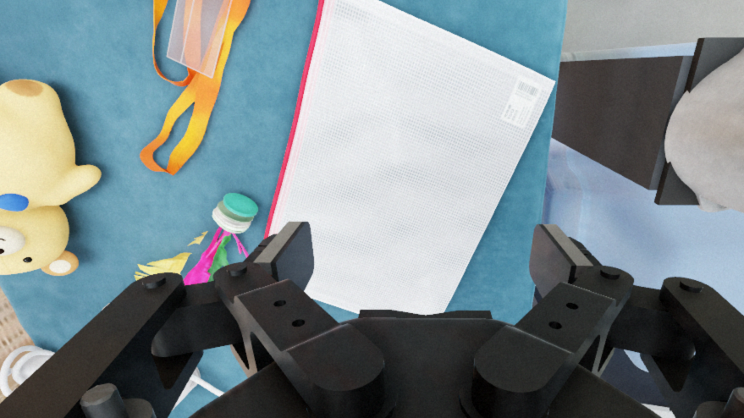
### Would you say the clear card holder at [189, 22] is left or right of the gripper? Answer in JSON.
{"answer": "left"}

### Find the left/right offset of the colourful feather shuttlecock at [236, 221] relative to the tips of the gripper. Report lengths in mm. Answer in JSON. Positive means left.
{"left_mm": 203}

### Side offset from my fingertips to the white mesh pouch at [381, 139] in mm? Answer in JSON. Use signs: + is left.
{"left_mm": 42}

